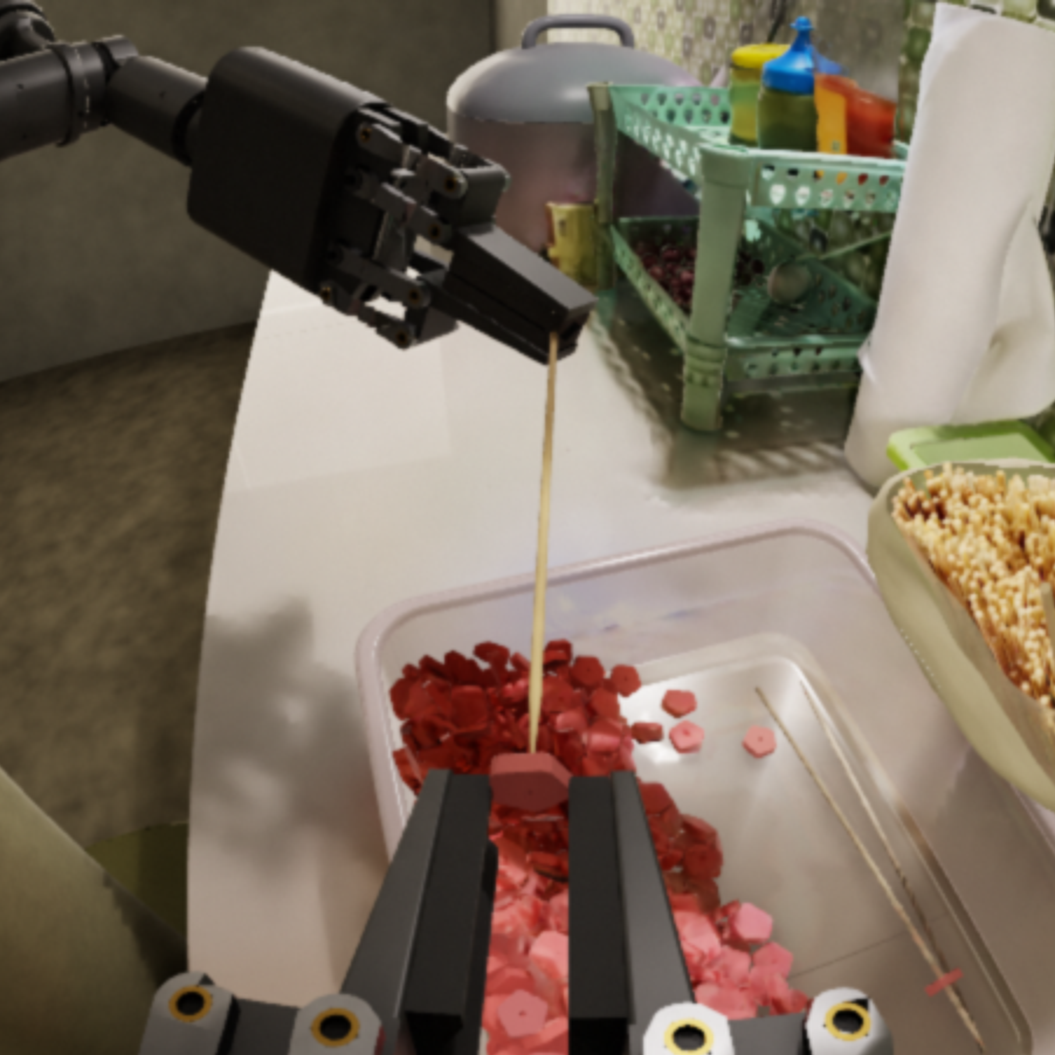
Query: Can I get the width of the red hexagonal chunk @ (548,782)? Reply in plain English.
Result: Somewhere near 14 millimeters.
Query: If you stretched a string from the wooden stick @ (541,635) straight to the mint green rack @ (723,167), how long would it be? Reply in plain English.
Result: I get 341 millimeters.
